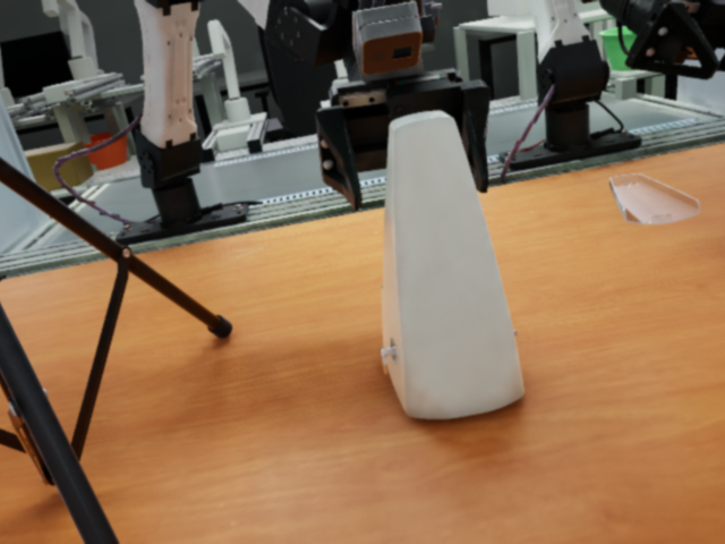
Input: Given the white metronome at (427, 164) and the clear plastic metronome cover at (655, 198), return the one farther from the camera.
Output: clear plastic metronome cover
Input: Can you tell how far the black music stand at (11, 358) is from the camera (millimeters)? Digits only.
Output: 270
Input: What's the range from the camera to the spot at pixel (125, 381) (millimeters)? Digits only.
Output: 528
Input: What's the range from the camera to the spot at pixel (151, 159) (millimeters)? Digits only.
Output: 823
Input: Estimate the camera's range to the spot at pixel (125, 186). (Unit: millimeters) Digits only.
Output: 1300
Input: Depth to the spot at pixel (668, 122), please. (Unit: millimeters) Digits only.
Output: 1025
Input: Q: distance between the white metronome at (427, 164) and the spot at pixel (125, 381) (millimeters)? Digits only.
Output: 339
